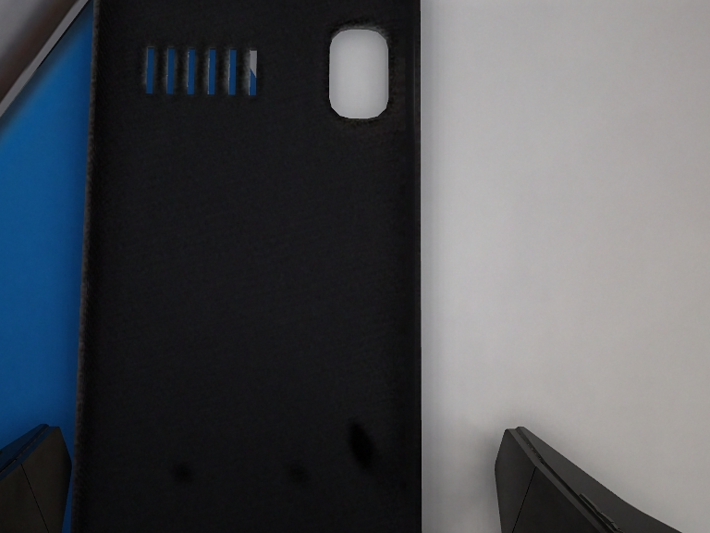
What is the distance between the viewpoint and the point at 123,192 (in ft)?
0.52

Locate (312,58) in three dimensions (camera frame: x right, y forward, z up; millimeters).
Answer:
(-7, 163, 34)

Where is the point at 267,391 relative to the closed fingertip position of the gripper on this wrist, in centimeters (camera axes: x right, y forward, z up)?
(-0.3, 1.1, 0.2)

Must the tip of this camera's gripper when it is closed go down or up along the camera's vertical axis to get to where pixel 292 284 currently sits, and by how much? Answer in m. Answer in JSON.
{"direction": "up", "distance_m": 0.019}

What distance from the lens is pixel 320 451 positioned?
15.4 centimetres

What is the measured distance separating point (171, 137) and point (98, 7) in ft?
0.08

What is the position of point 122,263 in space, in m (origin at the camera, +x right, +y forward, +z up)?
(-0.037, 0.156, 0.001)

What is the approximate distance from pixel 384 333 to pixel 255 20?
0.06 metres

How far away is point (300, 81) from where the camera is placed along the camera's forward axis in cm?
16.2

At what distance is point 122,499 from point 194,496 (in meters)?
0.01

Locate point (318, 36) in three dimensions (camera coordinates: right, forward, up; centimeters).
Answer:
(-0.6, 16.3, 3.8)

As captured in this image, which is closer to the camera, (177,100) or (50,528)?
(50,528)

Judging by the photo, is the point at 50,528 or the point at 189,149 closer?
the point at 50,528

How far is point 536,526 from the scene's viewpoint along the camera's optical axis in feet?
0.42

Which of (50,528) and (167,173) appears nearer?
(50,528)

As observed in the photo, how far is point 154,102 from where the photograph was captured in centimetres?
16.0

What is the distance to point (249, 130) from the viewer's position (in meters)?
0.16

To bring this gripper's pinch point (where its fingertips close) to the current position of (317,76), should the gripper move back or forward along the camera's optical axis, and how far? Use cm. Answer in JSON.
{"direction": "forward", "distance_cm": 1.8}

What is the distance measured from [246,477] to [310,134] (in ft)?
0.18

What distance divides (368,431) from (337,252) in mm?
29

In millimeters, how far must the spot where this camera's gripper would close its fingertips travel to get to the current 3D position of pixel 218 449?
15

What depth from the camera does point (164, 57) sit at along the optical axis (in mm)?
161

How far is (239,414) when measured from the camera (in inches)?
6.05

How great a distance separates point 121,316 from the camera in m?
0.15
